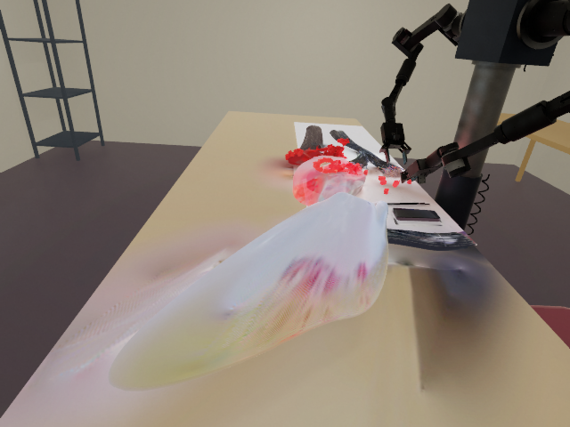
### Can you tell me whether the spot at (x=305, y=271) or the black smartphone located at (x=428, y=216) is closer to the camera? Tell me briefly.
Going with the spot at (x=305, y=271).

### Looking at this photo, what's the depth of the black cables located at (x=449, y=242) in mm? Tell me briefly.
Somewhere near 1093 mm.

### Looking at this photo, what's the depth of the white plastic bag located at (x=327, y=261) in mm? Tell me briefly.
The depth is 888 mm.

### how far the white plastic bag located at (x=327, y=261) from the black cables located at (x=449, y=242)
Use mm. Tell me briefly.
Straight line: 459 mm.

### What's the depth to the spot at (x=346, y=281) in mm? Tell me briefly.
Around 834 mm.

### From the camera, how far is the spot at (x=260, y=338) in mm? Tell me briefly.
That's 643 mm.

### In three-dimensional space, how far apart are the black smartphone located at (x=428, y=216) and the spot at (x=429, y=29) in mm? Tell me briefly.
That's roughly 962 mm.

